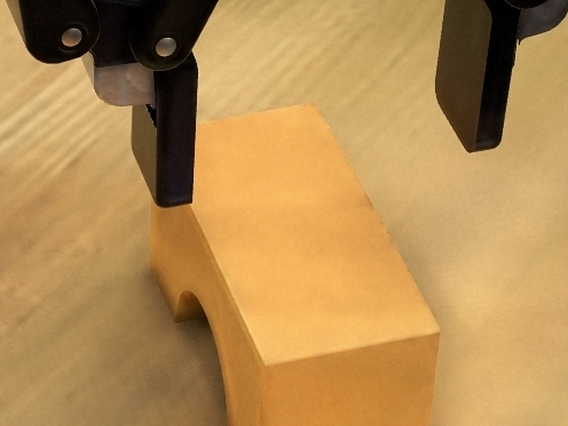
Q1. what is distance of the wooden arch block at pixel (270, 259) to the camera
Options: 283.3 centimetres | 622.3 centimetres | 58.7 centimetres | 129.0 centimetres
A1. 58.7 centimetres

Q2. I want to know how far point (103, 294) is from the camera.
Options: 63.5 centimetres | 188.5 centimetres | 36.8 centimetres | 109.4 centimetres
A2. 63.5 centimetres

Q3. Tell me the distance between point (62, 324) and point (371, 354).
Options: 4.3 centimetres | 8.5 centimetres
A3. 8.5 centimetres

Q4. Depth to point (411, 217), please.
Options: 37.3 centimetres | 116.9 centimetres | 66.1 centimetres
A4. 66.1 centimetres

Q5. depth of point (371, 354)
Options: 184.6 centimetres | 57.2 centimetres | 102.8 centimetres
A5. 57.2 centimetres

Q6. For this image, determine the depth of point (468, 124).
Options: 30.6 centimetres | 58.4 centimetres
A6. 58.4 centimetres

Q7. What's the 3D distance the wooden arch block at pixel (270, 259) to point (468, 124)?
Options: 10.6 centimetres | 23.1 centimetres | 2.3 centimetres | 4.9 centimetres
A7. 4.9 centimetres

Q8. How far is point (411, 217) to point (190, 195)?
Options: 10.6 centimetres | 6.6 centimetres
A8. 10.6 centimetres

